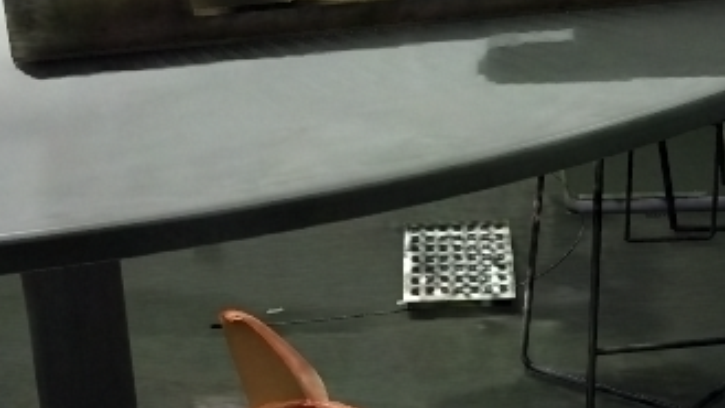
**Depth estimate for pixel <399, 80>, please. Answer in mm.**
approx. 587 mm

**What is the direct line distance between pixel <225, 93> and pixel <239, 80>? Answer in mm.**
approx. 15 mm

**Range to pixel <303, 371>? Answer in mm.**
approx. 2430 mm

**Relative to the camera, is pixel <239, 80> nearer than pixel <604, 389>? True or false?**
true

**Give the range difference of pixel <629, 49> relative to pixel <377, 151>. Answer in mm.**
approx. 82 mm

**Based on this photo, what's the distance between pixel <303, 371> and pixel <604, 389>? Answer in mm.**
approx. 483 mm

**Report the point-to-point distance between pixel <399, 80> and pixel <377, 151>. Answer in mm.**
approx. 70 mm

**Tell me the distance from the camera to pixel <225, 93>. Answer in mm.**
approx. 586 mm

